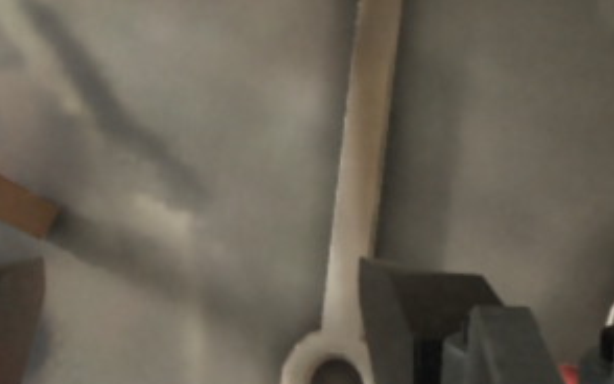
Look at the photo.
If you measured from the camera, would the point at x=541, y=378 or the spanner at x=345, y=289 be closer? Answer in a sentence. Comparing the point at x=541, y=378 and the spanner at x=345, y=289, the smaller distance from the camera belongs to the point at x=541, y=378.
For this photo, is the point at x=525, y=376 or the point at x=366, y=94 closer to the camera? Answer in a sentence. Measured from the camera, the closer of the point at x=525, y=376 and the point at x=366, y=94 is the point at x=525, y=376.
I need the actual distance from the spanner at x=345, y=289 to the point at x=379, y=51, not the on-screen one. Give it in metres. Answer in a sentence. The spanner at x=345, y=289 and the point at x=379, y=51 are 0.077 m apart.
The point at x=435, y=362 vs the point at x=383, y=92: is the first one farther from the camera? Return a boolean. false
